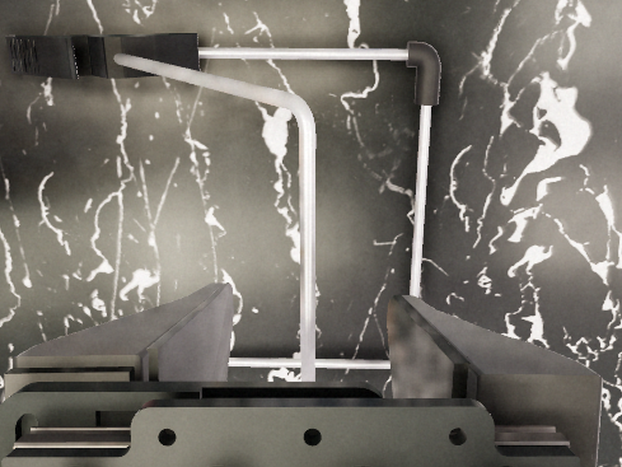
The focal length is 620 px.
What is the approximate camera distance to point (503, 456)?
8.5cm

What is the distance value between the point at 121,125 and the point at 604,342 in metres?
0.26

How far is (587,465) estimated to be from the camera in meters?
0.10

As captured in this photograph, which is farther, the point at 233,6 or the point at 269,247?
the point at 269,247

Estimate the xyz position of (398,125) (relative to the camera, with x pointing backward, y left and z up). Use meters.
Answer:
(-0.271, -0.039, 0.048)

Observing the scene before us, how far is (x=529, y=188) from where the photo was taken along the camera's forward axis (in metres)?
0.28

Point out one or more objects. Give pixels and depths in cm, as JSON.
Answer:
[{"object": "wire easel stand", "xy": [54, 54], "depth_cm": 23.6}]

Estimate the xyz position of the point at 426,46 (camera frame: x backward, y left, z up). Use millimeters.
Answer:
(-250, -47, 76)

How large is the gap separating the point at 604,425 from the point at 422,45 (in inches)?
8.81

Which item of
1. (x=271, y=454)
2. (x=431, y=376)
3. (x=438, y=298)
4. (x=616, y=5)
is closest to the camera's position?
(x=271, y=454)

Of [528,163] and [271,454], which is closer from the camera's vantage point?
[271,454]

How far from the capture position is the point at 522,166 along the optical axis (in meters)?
0.28

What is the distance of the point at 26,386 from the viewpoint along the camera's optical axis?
98 mm

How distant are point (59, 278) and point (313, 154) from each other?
7.42 inches

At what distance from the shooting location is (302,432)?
0.09m

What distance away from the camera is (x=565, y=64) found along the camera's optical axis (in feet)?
0.86

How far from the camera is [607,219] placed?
0.29m

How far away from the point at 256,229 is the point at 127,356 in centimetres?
18.8
